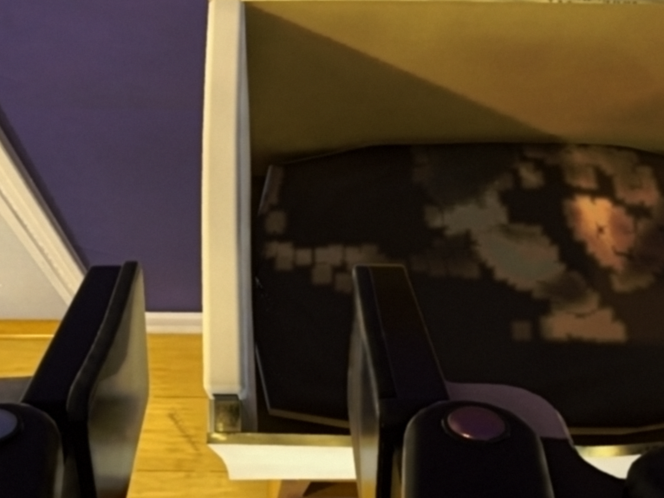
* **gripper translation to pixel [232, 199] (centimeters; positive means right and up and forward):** -0.3, 0.5, 3.7
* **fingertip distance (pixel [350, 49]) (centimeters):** 8.5
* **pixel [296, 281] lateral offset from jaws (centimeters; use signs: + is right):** 1.0
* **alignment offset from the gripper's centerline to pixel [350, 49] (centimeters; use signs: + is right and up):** 2.1, 2.4
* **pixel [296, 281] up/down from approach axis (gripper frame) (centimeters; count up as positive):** -3.4
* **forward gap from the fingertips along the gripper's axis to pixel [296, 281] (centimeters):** 8.6
